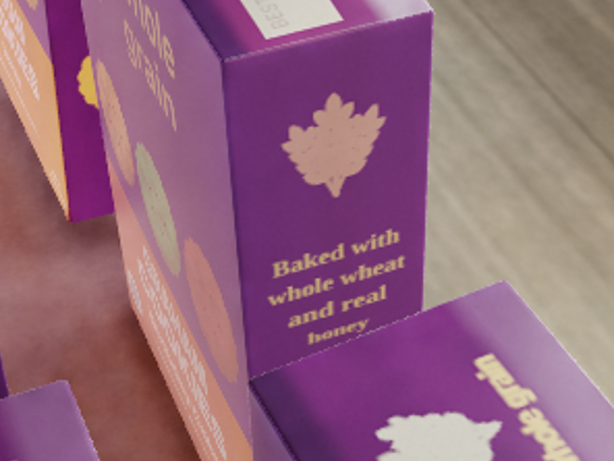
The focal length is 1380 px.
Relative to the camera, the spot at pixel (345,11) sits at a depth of 27.7 cm.
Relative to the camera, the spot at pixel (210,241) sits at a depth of 32.1 cm.
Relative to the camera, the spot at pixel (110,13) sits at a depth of 35.8 cm.
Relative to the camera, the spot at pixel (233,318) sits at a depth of 32.3 cm.
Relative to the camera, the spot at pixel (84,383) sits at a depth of 46.0 cm.
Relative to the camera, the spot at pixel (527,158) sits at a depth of 67.6 cm.
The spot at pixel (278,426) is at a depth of 20.0 cm.
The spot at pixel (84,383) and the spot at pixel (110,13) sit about 15.0 cm from each other.
